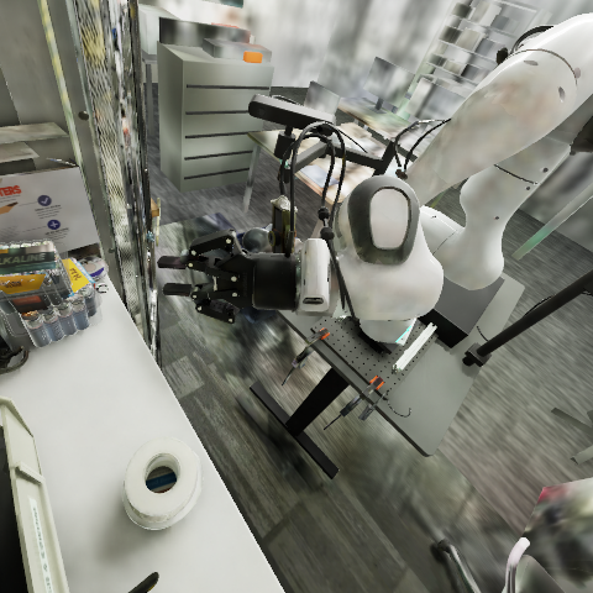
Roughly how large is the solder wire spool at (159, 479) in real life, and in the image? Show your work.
True size ~ 5.2 cm
Endpoints: (124, 479), (195, 479)
Apparent size = 195 - 124 = 71 px
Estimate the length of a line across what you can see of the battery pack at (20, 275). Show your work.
True size ~ 7.1 cm
Endpoints: (18, 242), (24, 312)
Apparent size = sqrt((24 - 18)**2 + (312 - 242)**2) = 70 px
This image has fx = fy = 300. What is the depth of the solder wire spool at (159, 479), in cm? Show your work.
Distance from the camera = focal length * true size / apparent size = 300 * 5.2 / 71 = 22.0 cm
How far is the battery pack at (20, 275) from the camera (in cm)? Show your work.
Distance from the camera = focal length * true size / apparent size = 300 * 7.1 / 70 = 30.4 cm
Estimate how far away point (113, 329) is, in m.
0.38
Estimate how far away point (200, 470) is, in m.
0.27
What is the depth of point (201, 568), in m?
0.25
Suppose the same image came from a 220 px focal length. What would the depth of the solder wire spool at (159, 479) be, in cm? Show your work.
Distance from the camera = focal length * true size / apparent size = 220 * 5.2 / 71 = 16.1 cm
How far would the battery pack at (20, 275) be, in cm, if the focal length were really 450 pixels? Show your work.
Distance from the camera = focal length * true size / apparent size = 450 * 7.1 / 70 = 45.6 cm
